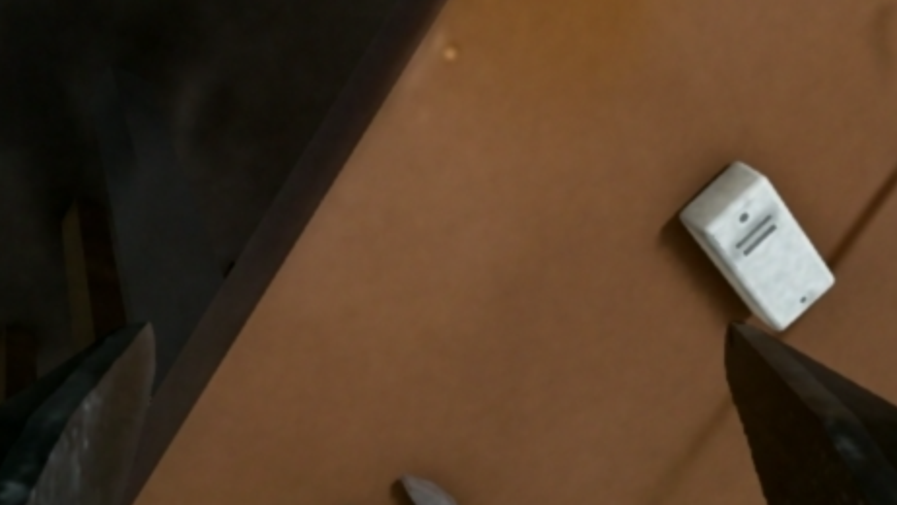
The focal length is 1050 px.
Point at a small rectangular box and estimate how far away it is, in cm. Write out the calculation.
Position in the image: (762, 220)
Edge pixels: (723, 273), (793, 218)
Size in pixels = sqrt((793 - 723)^2 + (273 - 218)^2) = 89 px
Real size: about 2.3 cm
Distance = focal length * real size / size in pixels = 1050 * 2.3 / 89 = 27.1 cm
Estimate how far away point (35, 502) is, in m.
0.09
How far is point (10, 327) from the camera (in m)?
1.02
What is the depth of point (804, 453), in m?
0.10
